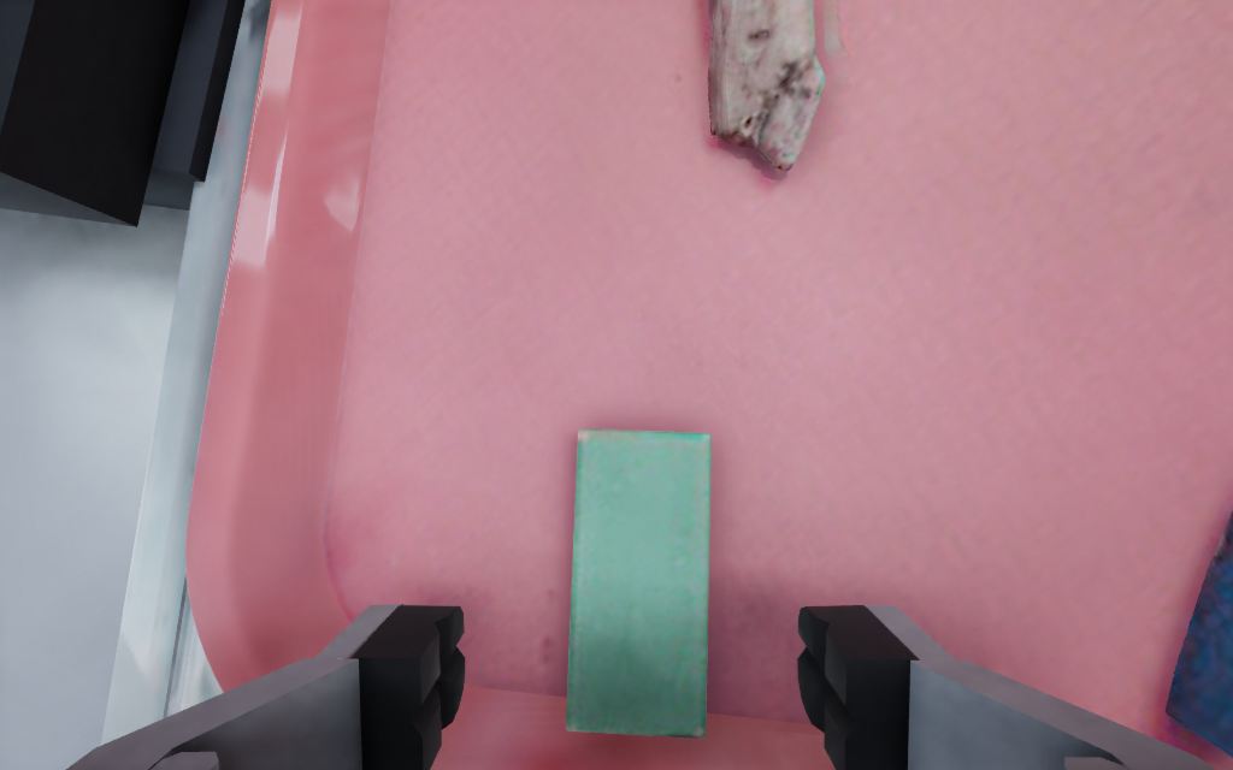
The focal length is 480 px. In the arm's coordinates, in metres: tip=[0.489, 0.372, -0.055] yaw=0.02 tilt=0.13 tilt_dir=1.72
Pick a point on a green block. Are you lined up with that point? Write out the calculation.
Green block: at (644, 501)
Going straight down, the gripper lands at: (630, 605)
Error right in the image ≈ 0.003 m
Error up in the image ≈ 0.021 m
Image right, in the arm's axes = (cos(yaw), sin(yaw)) = (cos(0.02), sin(0.02)) = (1.000, 0.020)
Image up, in the arm's axes = (-sin(yaw), cos(yaw)) = (-0.020, 1.000)
Move = error right × image right + error up × image up = 0.003 × (1.000, 0.020) + 0.021 × (-0.020, 1.000) = (0.003, 0.021) m
New position = tip + move = (0.489, 0.372) + (0.003, 0.021) = (0.492, 0.393) m
Distance to move = √(0.003² + 0.021²) = 0.021 m
Lined up (within 0.02 m)? 0.021 ≥ 0.02, so no
